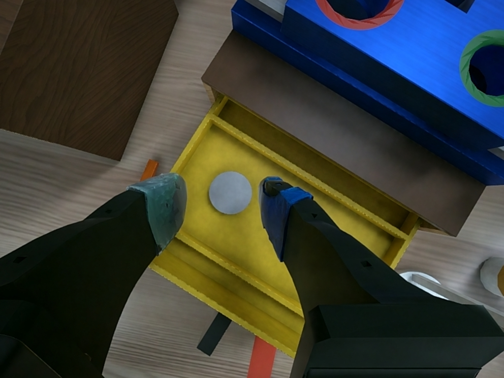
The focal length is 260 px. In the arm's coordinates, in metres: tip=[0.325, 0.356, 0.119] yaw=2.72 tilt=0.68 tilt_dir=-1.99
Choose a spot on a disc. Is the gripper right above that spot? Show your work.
Disc: pixel (227, 189)
Going straight down, the gripper lands at: (228, 180)
Offset right in the image: about -0.001 m
Offset up in the image: about -0.005 m
Image right, in the arm's axes = (cos(yaw), sin(yaw)) = (cos(2.72), sin(2.72)) = (-0.912, 0.409)
Image up, in the arm's axes = (-sin(yaw), cos(yaw)) = (-0.409, -0.912)
Move = offset right * image right + offset up * image up = -0.001 * (-0.912, 0.409) + (-0.005) * (-0.409, -0.912) = (0.003, 0.004) m
Goal = tip + move = (0.325, 0.356) + (0.003, 0.004) = (0.328, 0.360) m
Length of the move = sqrt(0.003^2 + 0.004^2) = 0.005 m
Lined up (within 0.02 m)? 0.005 < 0.02, so yes
